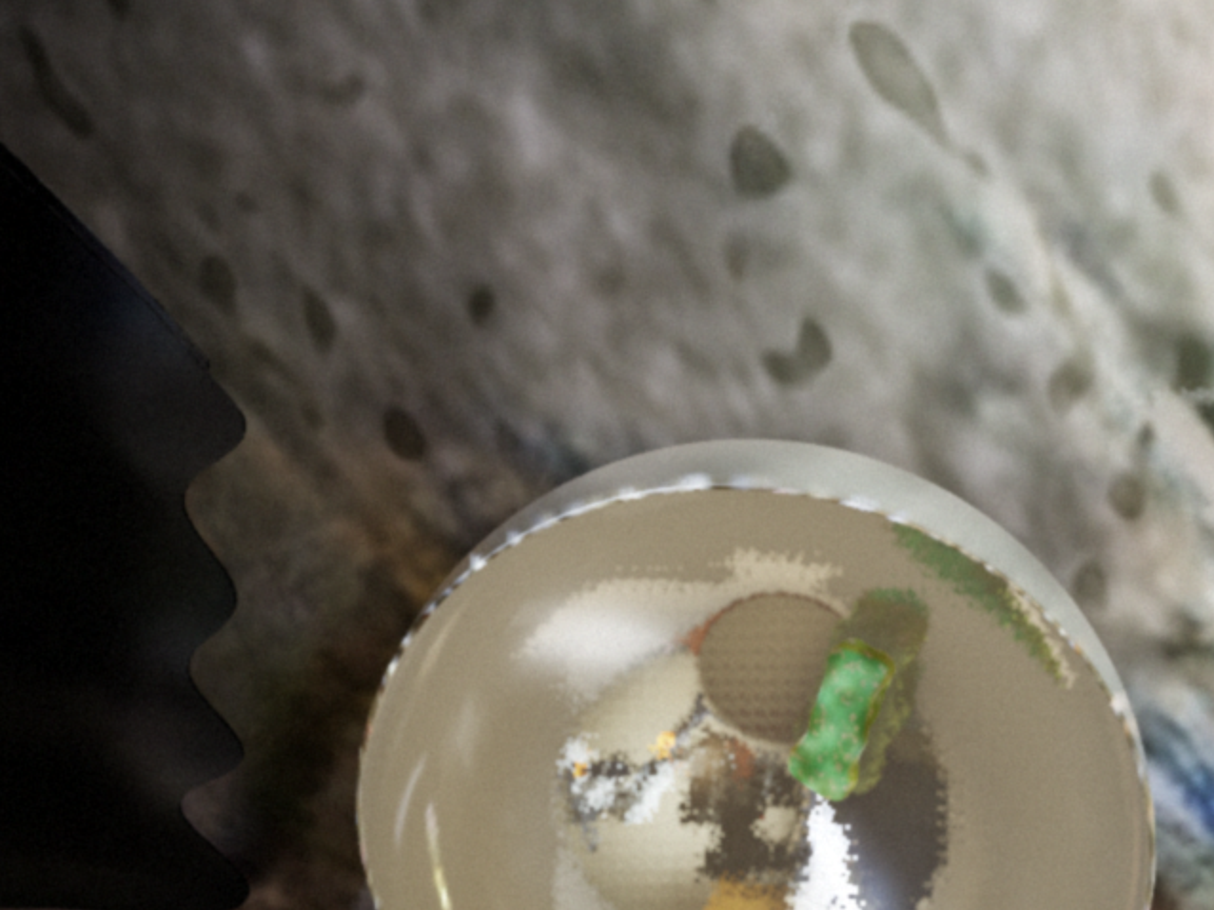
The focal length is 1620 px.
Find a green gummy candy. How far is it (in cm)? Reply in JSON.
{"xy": [847, 711], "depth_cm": 29.0}
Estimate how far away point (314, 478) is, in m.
0.30
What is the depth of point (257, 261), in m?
0.28
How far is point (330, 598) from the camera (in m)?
0.31
